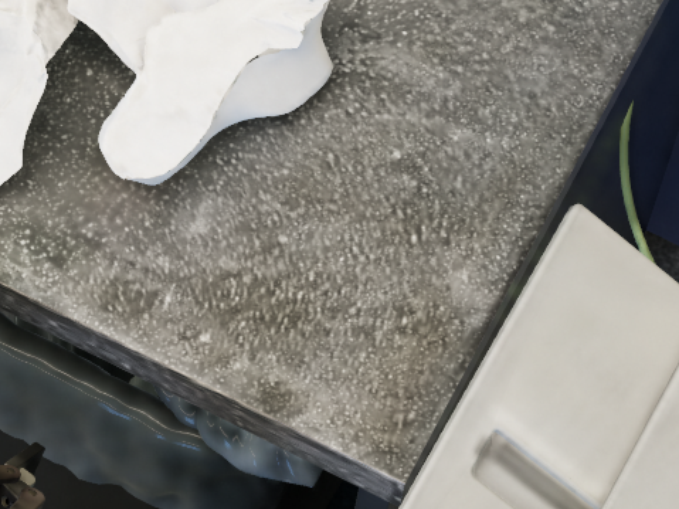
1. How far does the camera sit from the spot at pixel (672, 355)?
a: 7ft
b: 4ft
a
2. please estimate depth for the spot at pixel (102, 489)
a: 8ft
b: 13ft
a
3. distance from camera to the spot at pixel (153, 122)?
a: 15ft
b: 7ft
b
